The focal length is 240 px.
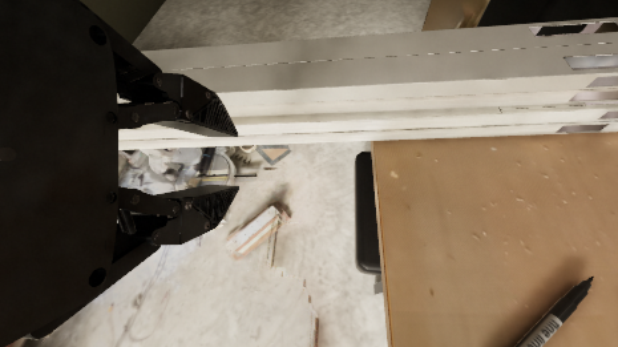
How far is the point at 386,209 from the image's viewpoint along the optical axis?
26.5 cm

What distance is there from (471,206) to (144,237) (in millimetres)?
292

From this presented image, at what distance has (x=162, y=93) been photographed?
0.112 meters

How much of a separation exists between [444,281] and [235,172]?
133.9 cm

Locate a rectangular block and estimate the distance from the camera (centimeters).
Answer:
[251,239], 118.9 centimeters

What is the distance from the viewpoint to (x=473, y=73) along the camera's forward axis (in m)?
0.241

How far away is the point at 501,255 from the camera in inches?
9.18

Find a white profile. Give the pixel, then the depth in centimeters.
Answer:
[234, 141], 31.7 centimeters

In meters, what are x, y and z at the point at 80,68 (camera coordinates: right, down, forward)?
(-0.060, -0.028, 0.061)

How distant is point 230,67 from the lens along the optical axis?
0.924ft

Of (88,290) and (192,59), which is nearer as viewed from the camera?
(88,290)

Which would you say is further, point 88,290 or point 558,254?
point 558,254

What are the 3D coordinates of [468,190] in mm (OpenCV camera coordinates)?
(179, 19, 267)

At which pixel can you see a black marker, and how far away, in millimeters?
[569, 307], 200 millimeters

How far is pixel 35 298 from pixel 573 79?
38.8 cm

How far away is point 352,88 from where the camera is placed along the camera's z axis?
0.820ft

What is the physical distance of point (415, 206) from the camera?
264 millimetres

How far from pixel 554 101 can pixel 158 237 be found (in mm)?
386

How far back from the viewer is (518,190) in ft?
0.859

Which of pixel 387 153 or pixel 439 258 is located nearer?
pixel 439 258
